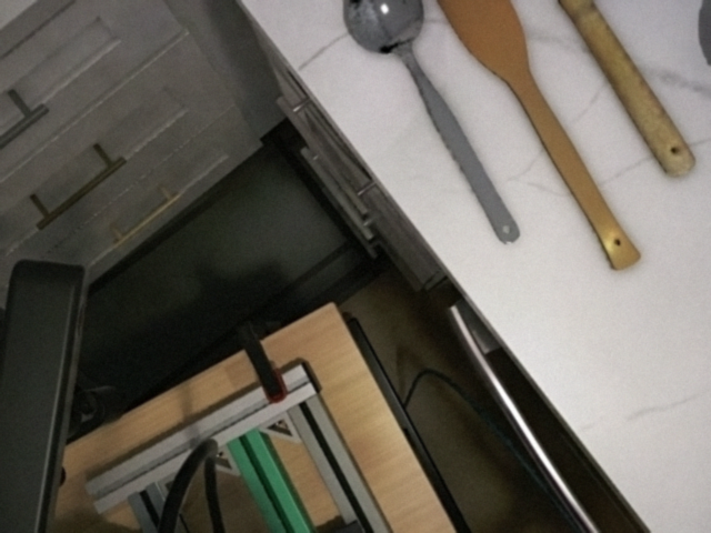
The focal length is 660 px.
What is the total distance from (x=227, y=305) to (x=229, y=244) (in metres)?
0.140

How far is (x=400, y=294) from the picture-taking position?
4.863ft

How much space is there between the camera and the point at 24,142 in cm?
81.6

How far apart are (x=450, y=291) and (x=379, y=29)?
0.295m

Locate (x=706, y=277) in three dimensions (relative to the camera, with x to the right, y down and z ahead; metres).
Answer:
(0.299, 0.009, 0.559)

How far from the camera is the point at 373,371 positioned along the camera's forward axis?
134.5cm

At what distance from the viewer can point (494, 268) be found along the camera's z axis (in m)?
0.568

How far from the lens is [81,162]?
95.9cm

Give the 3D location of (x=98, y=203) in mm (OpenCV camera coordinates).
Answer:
(-426, -104, 1087)

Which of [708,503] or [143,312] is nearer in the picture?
[708,503]

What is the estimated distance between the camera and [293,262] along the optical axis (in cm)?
149.4

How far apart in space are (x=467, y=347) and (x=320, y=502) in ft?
0.839

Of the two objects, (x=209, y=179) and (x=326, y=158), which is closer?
(x=326, y=158)

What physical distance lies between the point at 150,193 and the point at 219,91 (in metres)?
0.281

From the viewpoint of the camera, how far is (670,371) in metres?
0.554

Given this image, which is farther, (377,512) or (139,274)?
(139,274)

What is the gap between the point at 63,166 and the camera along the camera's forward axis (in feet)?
3.061
